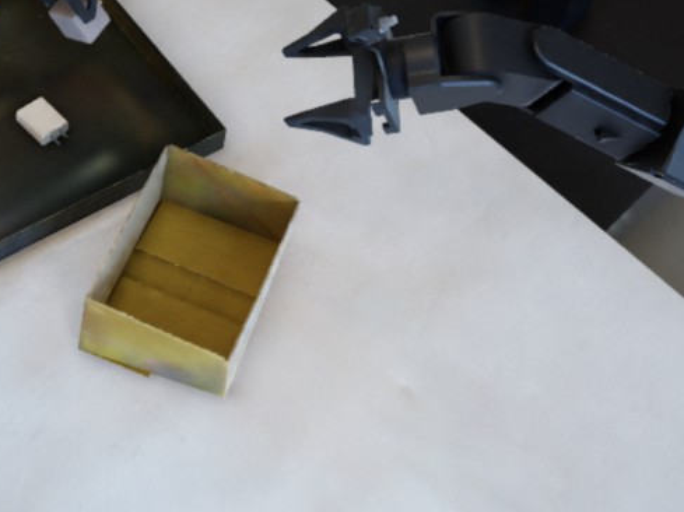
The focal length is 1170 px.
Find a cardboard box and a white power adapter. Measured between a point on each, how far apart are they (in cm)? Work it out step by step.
Cardboard box: pixel (174, 239), depth ≈ 118.5 cm
White power adapter: pixel (49, 129), depth ≈ 124.6 cm
Gap across the image ≈ 17.9 cm
Depth gap = 124.6 - 118.5 = 6.1 cm
Total distance = sqrt(gap across the image^2 + depth gap^2) = sqrt(17.9^2 + 6.1^2) = 18.9 cm
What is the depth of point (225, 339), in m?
1.128
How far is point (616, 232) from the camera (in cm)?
154.5
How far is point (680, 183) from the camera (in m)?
1.059
